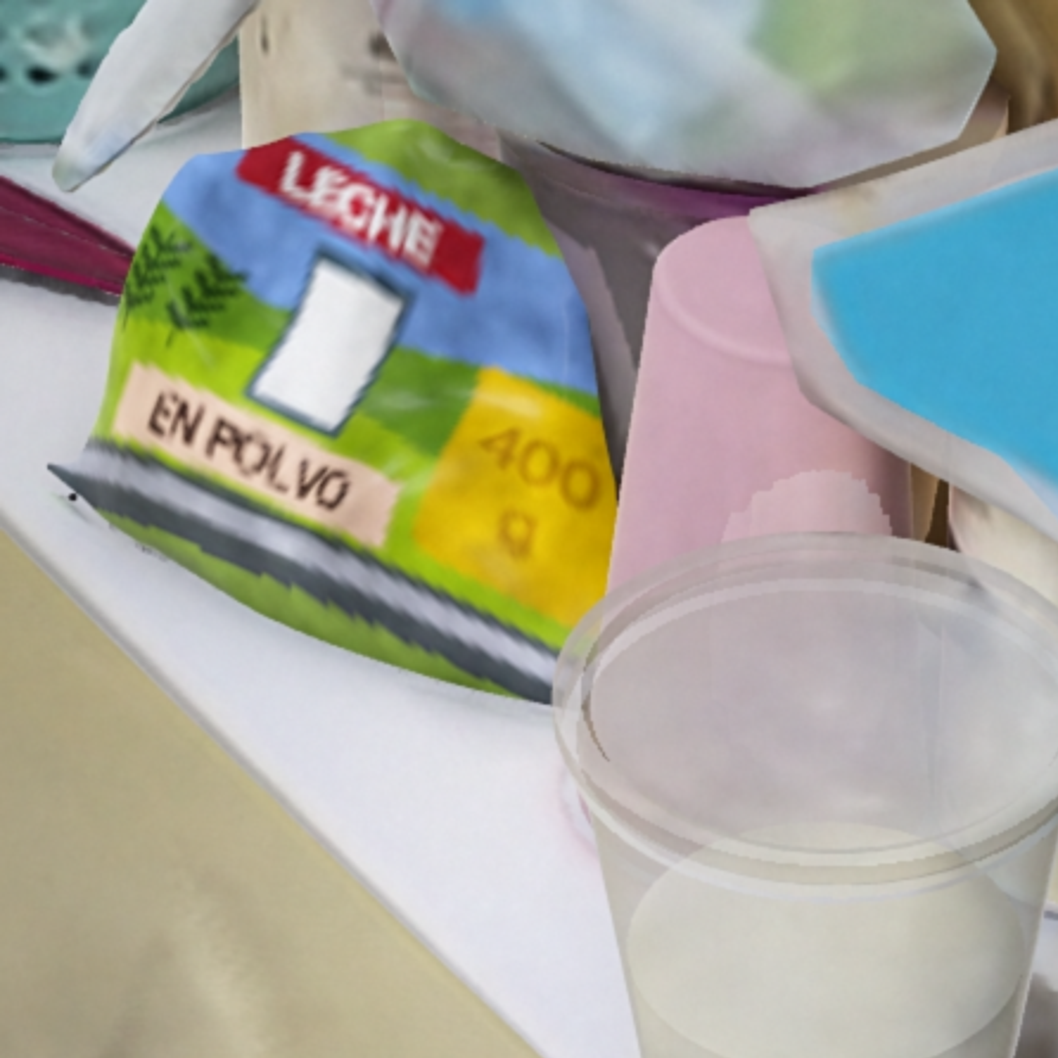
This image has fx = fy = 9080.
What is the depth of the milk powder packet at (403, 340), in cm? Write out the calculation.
Real size ≈ 11.9 cm
Edges: (286, 626), (481, 153)
Size in pixels = √((481 − 286)² + (626 − 153)²) = 512 px
Distance from the camera = focal length × real size ÷ size in pixels = 9080 × 11.9 ÷ 512 = 211.0 cm
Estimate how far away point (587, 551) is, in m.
2.093
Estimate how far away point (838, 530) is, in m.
2.002
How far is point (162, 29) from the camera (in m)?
1.995
